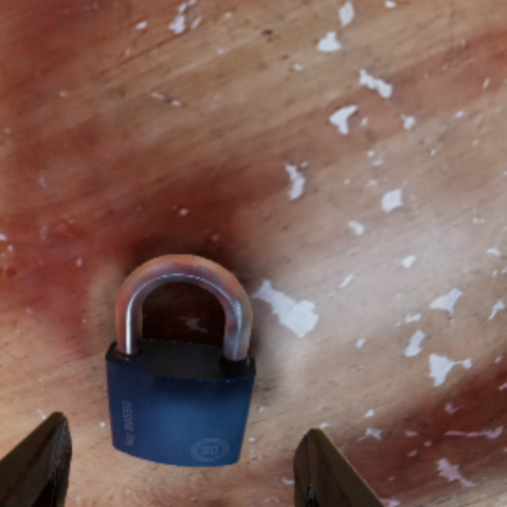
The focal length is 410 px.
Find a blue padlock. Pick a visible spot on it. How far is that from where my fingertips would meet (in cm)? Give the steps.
Where the fingertips would meet: pixel (185, 445), depth ≈ 9.1 cm
Blue padlock: pixel (160, 399), depth ≈ 9.2 cm
Forward = object depth - fingertip depth = 9.2 - 9.1 = 0.1 cm
Right of the fingertips ≈ -0.6 cm
Down from the fingertips ≈ -1.3 cm
Distance = sqrt(forward^2 + right^2 + down^2) = sqrt(0.1^2 + (-0.6)^2 + (-1.3)^2) = 1.4 cm
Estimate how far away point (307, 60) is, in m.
0.082
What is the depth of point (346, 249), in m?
0.095
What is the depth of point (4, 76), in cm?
8.6
